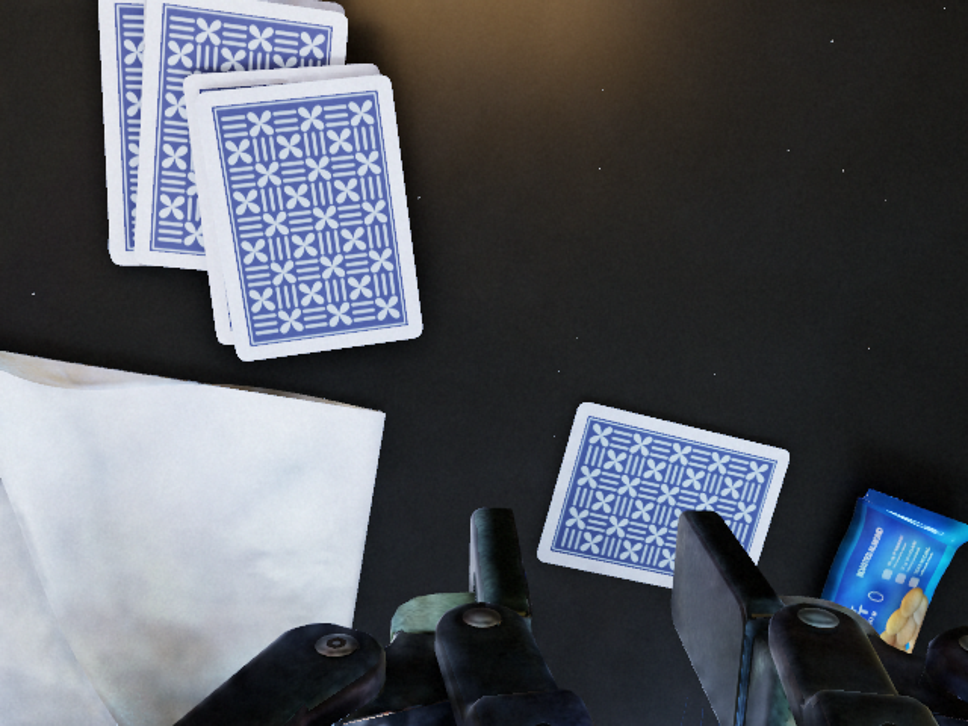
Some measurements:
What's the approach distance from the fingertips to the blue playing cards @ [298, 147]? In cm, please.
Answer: 16.9 centimetres
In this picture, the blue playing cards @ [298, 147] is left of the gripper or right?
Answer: Left
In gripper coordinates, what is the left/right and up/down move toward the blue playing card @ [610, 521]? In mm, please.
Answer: 37 millimetres right and 72 millimetres down
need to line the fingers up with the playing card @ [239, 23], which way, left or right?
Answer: Left
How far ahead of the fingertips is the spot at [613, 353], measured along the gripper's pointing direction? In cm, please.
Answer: 18.7 centimetres
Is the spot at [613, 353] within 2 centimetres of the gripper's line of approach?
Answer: No
